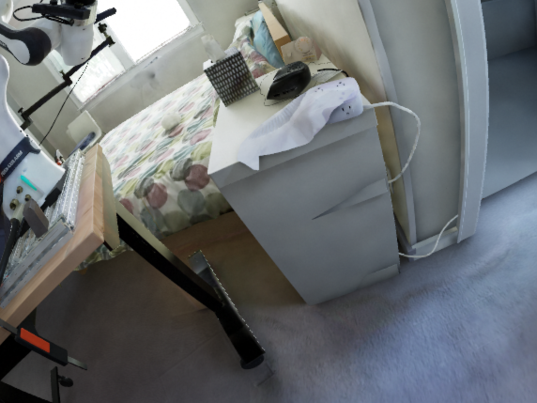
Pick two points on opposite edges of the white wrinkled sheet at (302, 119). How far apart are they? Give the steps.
True size ≈ 22.8 cm
Opposite edges: (244, 163), (342, 90)
Size in the image = √((342 - 244)² + (163 - 90)²) = 122 px
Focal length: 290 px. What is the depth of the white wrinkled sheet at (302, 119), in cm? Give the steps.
Distance from the camera = focal length × true size / size in the image = 290 × 22.8 / 122 = 54.2 cm
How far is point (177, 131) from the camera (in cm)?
167.7
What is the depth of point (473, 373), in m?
0.572
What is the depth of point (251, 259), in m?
1.286
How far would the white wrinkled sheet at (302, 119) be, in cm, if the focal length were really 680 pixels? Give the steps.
Distance from the camera = focal length × true size / size in the image = 680 × 22.8 / 122 = 127.1 cm
